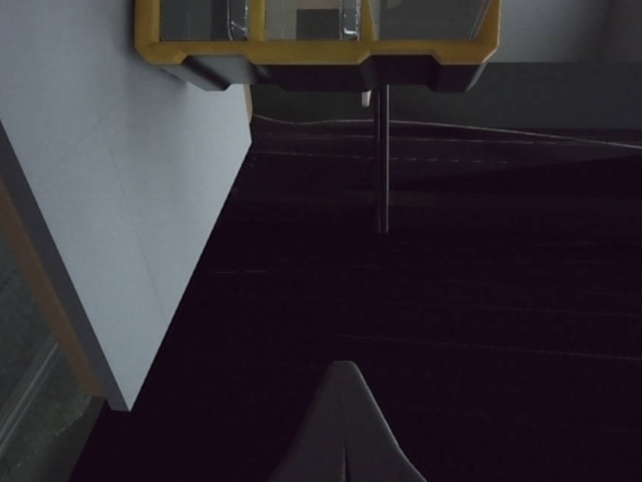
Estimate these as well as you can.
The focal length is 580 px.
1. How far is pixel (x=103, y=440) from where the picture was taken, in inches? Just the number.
55.9
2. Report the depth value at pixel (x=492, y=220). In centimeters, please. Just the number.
173.6
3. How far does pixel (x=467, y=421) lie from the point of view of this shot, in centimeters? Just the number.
135.8
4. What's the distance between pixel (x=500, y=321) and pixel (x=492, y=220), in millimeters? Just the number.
322
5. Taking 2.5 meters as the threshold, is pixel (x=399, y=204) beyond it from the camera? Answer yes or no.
no
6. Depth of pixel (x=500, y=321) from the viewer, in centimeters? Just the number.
158.2
